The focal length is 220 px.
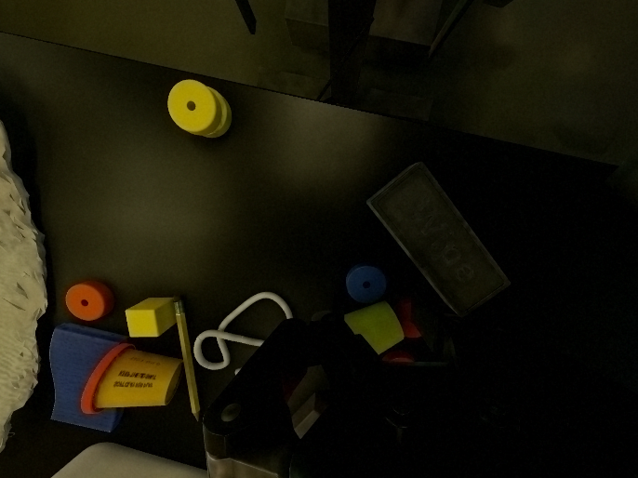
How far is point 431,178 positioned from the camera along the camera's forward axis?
0.160 m

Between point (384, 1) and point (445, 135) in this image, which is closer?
point (445, 135)

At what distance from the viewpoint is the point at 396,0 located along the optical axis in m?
0.577

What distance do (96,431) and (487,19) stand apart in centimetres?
141.8

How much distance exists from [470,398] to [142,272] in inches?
10.37

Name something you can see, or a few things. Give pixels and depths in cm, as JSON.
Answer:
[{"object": "white cord", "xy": [254, 341], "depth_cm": 21.8}, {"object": "grey block", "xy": [407, 211], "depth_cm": 16.7}, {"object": "yellow disc", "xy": [189, 110], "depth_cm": 16.9}, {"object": "blue disc", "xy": [374, 276], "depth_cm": 19.3}, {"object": "yellow pencil", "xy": [183, 328], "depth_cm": 22.0}, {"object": "yellow block", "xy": [158, 321], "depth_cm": 20.1}]

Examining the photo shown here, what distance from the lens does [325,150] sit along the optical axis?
0.188 metres

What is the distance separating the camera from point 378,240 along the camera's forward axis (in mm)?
199

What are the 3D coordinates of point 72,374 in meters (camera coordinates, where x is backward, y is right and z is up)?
(-0.231, -0.239, -0.132)

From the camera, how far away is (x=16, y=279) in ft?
0.694

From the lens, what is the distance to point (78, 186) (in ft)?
0.687

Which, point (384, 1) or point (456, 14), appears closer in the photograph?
point (456, 14)

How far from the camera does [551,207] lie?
18.3 centimetres

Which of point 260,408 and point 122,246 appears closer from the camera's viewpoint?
point 260,408

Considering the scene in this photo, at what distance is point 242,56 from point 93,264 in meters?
0.948

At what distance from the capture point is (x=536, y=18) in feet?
2.443

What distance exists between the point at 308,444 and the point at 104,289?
254mm

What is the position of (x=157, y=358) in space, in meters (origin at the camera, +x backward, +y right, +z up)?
(-0.216, -0.149, -0.112)
